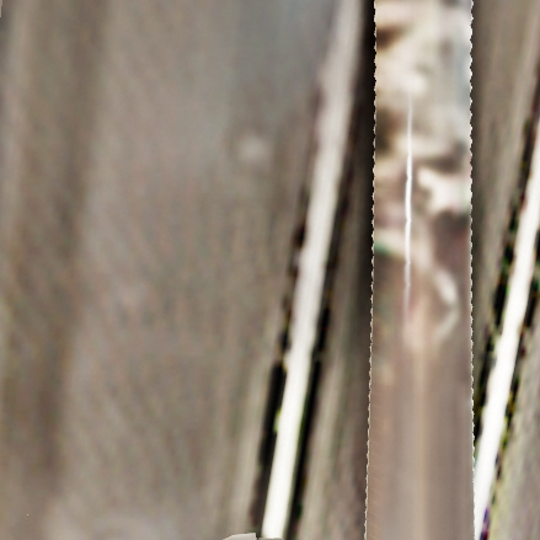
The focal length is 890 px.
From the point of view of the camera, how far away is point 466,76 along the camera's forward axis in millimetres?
88

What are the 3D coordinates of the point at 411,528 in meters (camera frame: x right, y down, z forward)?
(0.015, 0.028, 0.096)

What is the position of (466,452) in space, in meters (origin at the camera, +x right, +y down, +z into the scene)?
(0.022, 0.020, 0.097)

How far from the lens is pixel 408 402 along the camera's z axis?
93 millimetres

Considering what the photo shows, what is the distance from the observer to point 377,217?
9.1cm

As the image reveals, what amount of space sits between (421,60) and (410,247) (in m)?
0.019

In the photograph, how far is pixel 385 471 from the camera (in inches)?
3.76

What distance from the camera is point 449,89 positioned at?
86 millimetres

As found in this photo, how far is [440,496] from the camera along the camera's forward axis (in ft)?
0.315

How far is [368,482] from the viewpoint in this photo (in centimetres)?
9.8

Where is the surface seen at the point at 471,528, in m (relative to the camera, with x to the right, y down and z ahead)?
(0.023, 0.029, 0.100)

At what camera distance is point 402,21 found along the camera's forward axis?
0.084 m

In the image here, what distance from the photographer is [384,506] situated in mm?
97
